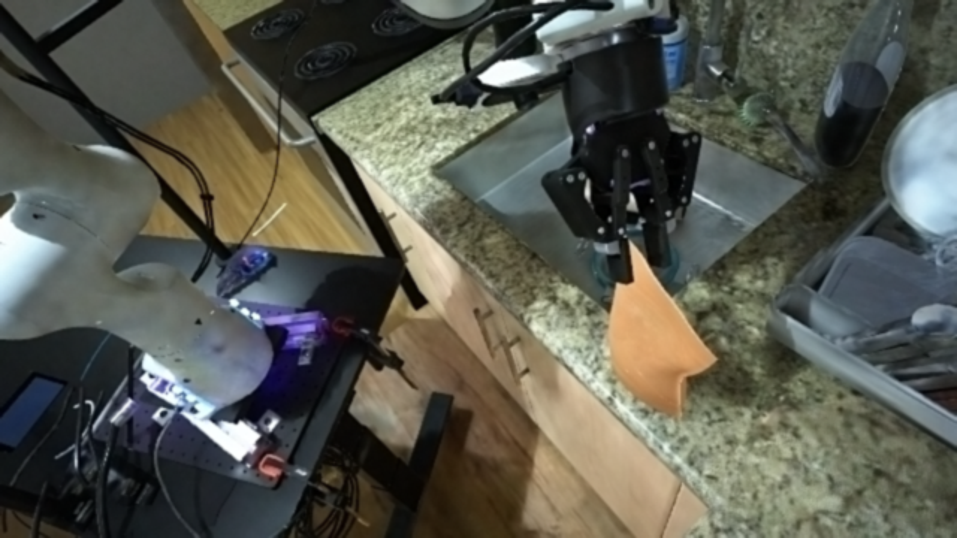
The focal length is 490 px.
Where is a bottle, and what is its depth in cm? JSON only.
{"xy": [865, 62], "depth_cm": 63.4}
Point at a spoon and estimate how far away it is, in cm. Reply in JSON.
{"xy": [930, 323], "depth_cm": 43.1}
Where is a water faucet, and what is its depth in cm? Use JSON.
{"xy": [702, 91], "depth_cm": 90.1}
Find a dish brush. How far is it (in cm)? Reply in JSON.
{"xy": [767, 106], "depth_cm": 80.1}
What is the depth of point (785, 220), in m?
0.717
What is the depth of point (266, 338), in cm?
84.3
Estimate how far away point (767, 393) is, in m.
0.574
